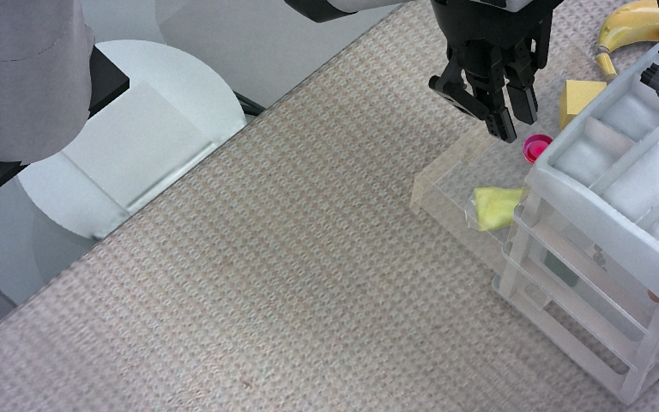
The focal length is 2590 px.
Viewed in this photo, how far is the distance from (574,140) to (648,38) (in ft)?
0.99

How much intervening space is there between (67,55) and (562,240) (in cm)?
43.2

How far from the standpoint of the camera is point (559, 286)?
2102 mm

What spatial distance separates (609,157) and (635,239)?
0.333 ft

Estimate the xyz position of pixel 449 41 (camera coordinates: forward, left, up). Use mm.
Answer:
(2110, -98, 134)

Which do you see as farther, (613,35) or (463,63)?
(613,35)

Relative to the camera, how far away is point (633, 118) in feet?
6.69

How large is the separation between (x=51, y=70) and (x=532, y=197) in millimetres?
407

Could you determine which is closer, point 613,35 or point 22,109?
point 22,109

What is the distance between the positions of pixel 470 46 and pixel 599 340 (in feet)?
0.85

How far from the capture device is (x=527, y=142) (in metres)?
2.23

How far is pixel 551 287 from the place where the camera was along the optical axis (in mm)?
2101

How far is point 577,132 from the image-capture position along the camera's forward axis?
2015 mm

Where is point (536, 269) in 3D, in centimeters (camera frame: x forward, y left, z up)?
(210.8, -16.9, -5.1)

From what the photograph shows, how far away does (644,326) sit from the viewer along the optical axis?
2021 millimetres

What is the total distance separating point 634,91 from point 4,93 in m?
0.51

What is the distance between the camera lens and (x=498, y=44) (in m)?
2.04

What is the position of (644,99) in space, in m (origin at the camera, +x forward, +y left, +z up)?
(2.048, -0.250, 0.084)

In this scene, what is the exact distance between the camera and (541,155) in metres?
1.99

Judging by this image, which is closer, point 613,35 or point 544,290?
point 544,290

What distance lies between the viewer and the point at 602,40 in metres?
2.28
